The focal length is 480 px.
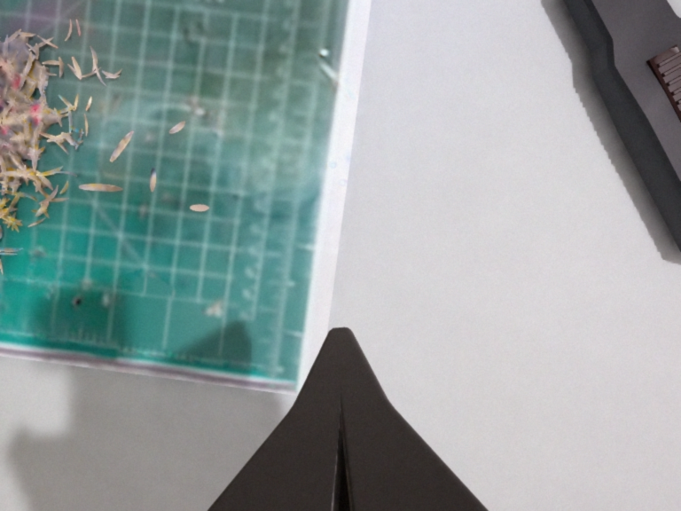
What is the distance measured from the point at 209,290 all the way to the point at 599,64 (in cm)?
18.7

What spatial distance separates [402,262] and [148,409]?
13.0 cm

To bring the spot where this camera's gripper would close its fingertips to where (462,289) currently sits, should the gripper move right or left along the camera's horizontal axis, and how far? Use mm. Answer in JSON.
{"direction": "right", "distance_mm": 53}

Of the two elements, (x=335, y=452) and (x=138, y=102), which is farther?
(x=138, y=102)

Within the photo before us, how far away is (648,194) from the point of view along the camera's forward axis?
0.679ft

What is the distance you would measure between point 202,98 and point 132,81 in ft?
0.101

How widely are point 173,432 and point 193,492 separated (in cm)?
2.9

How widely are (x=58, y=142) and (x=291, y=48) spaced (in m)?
0.106

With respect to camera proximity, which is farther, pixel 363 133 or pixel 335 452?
pixel 363 133

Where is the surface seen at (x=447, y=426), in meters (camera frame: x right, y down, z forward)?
(0.047, 0.076, 0.212)

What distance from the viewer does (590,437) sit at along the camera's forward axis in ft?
0.695

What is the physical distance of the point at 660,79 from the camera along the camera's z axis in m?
0.184

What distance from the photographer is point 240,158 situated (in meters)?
0.205

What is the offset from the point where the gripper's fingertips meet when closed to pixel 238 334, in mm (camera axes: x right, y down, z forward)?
(-45, 13, 98)

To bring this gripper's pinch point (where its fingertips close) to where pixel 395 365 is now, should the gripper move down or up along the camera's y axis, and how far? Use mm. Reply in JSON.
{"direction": "down", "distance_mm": 27}

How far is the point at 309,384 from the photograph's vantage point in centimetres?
8.0

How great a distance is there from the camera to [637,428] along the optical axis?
21.2cm

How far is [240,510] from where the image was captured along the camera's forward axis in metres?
0.053

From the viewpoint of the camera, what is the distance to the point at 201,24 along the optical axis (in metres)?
0.203

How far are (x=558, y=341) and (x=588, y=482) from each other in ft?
0.213

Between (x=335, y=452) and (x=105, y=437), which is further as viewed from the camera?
(x=105, y=437)

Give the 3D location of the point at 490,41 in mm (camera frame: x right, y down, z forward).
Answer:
(64, -92, 205)

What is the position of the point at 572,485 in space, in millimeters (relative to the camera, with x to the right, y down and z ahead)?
(103, 103, 213)

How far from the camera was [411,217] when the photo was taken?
0.208 m

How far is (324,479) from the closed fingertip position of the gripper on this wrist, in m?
0.054
